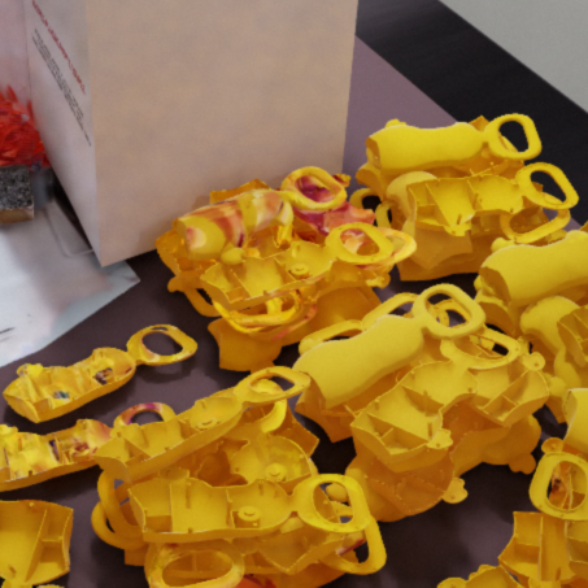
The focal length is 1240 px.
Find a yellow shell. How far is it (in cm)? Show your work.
Position in the image: (77, 382)
Opposite edges: (6, 400), (196, 343)
Apparent span = √((196 − 6)² + (400 − 343)²) = 198 px
Real span ≈ 22.6 cm
Depth = focal length × real span / apparent span = 1240 × 22.6 / 198 = 141.5 cm
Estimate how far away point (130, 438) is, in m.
1.249
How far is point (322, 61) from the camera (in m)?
1.538
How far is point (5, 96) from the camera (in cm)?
180.6
